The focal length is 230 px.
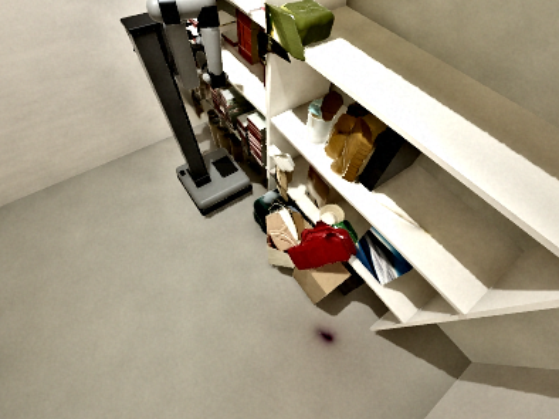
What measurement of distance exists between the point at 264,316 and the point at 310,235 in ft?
2.322

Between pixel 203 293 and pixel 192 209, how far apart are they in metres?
0.726

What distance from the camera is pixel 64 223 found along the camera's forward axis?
184.2 cm

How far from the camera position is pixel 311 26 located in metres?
0.842

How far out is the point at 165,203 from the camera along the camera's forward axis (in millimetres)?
1982

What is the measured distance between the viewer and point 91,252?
172.9 cm

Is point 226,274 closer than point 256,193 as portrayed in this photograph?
Yes

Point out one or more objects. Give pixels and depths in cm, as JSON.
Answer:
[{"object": "carton", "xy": [318, 279], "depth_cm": 130.2}, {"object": "red bag", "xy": [314, 240], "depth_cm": 122.1}]

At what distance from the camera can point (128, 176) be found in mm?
2113

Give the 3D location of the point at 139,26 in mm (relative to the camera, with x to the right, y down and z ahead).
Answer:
(-572, -744, 992)

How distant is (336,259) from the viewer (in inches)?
47.05

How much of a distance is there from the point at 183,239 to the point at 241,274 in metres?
0.560

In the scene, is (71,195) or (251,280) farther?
(71,195)

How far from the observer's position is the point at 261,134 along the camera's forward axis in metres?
1.383

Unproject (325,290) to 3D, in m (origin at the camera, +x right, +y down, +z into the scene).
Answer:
(0.260, 0.460, 1.270)

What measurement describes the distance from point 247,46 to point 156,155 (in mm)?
1350

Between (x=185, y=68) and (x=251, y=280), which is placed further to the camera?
(x=251, y=280)

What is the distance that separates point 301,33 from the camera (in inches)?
33.37
